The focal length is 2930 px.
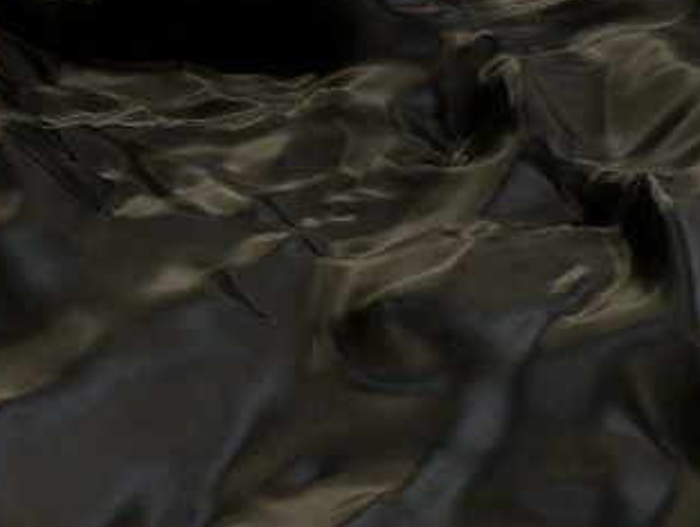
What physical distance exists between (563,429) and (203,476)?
0.055 metres

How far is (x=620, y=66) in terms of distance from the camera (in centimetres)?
54.0

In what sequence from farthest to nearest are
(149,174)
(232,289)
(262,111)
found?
(262,111) > (149,174) > (232,289)

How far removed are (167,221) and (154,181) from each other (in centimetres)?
2.1

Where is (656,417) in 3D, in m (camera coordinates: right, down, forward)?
(0.047, 0.024, 0.448)

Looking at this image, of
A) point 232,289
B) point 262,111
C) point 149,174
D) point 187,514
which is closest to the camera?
point 187,514

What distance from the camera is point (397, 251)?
488mm

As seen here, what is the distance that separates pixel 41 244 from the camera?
0.468 m

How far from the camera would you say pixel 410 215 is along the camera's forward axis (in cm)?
50.5

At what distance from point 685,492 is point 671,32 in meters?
0.136

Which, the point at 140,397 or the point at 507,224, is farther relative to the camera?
the point at 507,224

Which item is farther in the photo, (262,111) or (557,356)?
(262,111)

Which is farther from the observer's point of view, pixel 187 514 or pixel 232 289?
pixel 232 289

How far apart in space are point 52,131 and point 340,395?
8.2cm

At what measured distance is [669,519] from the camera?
43.3 cm

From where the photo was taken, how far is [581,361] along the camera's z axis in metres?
0.456

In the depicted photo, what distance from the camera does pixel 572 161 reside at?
51.0cm

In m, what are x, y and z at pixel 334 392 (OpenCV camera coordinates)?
(-0.002, 0.020, 0.460)

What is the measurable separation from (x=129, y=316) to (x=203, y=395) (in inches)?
0.72

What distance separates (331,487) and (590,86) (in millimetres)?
122

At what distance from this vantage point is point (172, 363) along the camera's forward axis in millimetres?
454

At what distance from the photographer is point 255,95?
1.818 feet

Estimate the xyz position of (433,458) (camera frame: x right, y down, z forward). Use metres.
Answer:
(0.013, 0.030, 0.446)
